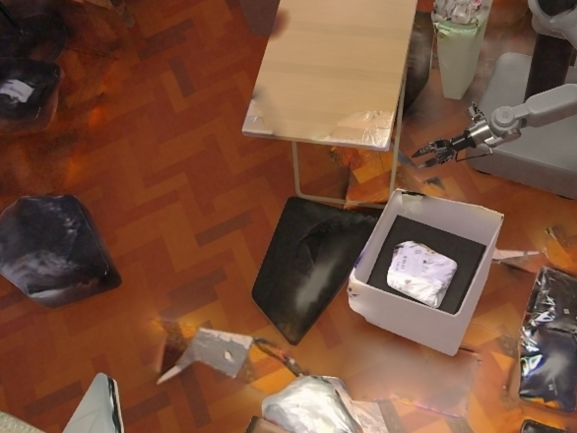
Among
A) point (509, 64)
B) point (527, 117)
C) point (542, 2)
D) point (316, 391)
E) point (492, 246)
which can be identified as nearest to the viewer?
point (542, 2)

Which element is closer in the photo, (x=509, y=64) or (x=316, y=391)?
(x=316, y=391)

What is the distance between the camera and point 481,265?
92.49 inches

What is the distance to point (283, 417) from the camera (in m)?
2.599

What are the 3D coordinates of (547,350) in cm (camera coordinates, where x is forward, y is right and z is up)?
(258.6, 94.7, -49.0)

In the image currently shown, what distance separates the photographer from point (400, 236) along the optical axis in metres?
2.582

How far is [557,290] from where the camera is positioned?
8.793ft

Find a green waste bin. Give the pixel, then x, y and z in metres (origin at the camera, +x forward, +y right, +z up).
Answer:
(461, 61), at (2.887, 0.706, 0.633)

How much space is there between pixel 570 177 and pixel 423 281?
0.747m

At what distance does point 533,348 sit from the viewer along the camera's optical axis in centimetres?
260.5

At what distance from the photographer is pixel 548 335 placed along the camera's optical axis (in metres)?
2.612

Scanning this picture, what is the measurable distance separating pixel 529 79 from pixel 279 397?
150.8 cm

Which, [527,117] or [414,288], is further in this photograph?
[414,288]

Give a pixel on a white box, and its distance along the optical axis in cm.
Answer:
[443, 228], 265.6 cm

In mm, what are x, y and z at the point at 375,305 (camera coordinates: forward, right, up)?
(2539, 313, -320)

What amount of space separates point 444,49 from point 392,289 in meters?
1.027

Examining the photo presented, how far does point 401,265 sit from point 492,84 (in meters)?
0.920

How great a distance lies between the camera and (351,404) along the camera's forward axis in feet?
8.775

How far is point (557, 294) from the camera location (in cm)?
267.3
